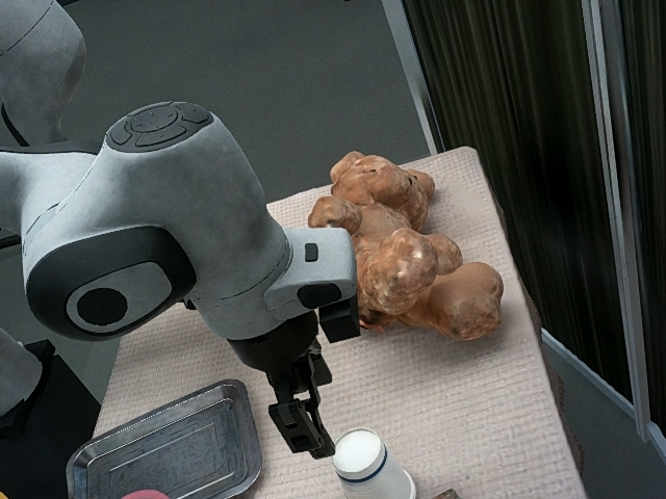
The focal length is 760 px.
Compared with the point at (5, 14), is the point at (324, 269) closer to the camera? Answer: yes
Compared with the point at (162, 226), is the point at (16, 48) closer to the camera? Answer: no
Compared with the point at (344, 160), is the point at (374, 253) closer to the camera? Answer: yes
Work out how far the point at (245, 396) is from the camera's viewpoint. Tell me briefly. Answer: The estimated depth of the point at (245, 396) from the camera is 973 millimeters.
